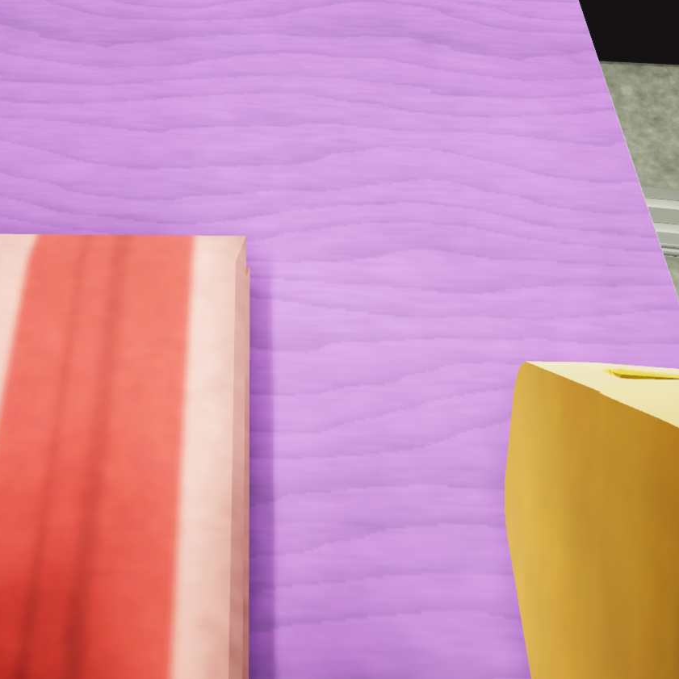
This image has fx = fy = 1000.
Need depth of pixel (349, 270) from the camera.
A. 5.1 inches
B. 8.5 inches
A.
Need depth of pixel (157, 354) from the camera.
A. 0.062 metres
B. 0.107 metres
B.
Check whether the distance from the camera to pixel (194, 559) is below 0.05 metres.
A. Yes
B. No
B.
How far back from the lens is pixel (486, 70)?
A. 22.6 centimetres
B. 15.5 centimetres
B.
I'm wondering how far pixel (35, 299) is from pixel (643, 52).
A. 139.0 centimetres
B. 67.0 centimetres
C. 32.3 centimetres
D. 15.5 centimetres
A.
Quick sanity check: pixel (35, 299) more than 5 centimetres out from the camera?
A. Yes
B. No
A.
